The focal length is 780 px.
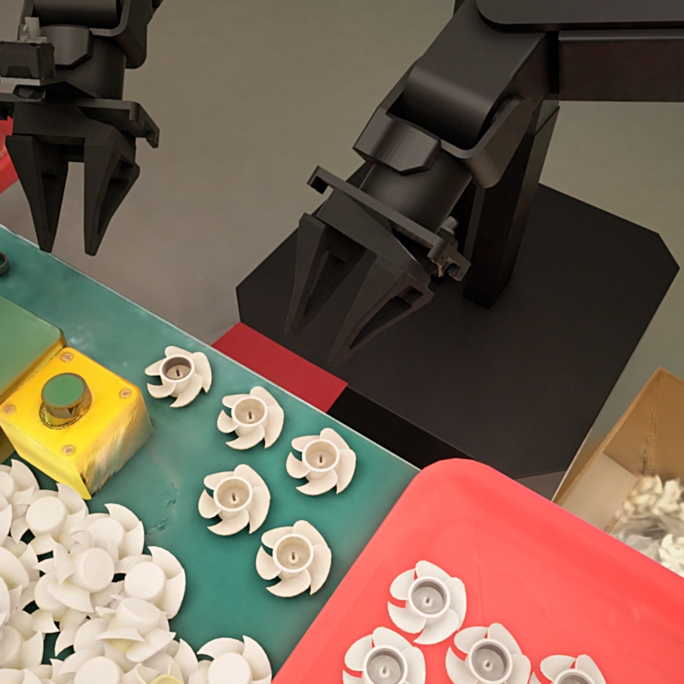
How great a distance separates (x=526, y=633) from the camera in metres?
0.463

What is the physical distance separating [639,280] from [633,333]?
0.123 metres

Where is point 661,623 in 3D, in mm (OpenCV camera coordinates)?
(192, 169, 465)

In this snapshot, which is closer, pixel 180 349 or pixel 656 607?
pixel 656 607

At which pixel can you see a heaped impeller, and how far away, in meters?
(140, 635), 0.424 meters

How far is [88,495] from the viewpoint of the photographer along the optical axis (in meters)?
0.511

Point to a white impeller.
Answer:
(196,377)

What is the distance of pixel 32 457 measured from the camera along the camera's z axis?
1.688ft

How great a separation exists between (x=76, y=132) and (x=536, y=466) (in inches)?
31.82

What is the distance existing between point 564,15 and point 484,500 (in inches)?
11.68

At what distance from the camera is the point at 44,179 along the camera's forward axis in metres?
0.572

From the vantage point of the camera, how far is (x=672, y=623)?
462mm

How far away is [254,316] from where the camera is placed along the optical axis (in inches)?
49.87

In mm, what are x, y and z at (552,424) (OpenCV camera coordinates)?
(313, 123, 1151)

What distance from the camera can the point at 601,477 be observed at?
1.143 metres

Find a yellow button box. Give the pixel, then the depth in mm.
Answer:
(103, 418), 492 mm

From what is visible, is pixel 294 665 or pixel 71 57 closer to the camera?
pixel 294 665

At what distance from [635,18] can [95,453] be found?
0.410 metres

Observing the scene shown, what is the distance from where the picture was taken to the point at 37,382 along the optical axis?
50.7cm

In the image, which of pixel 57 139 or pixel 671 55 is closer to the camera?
pixel 671 55

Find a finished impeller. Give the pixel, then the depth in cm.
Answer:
(441, 595), 46.4 cm
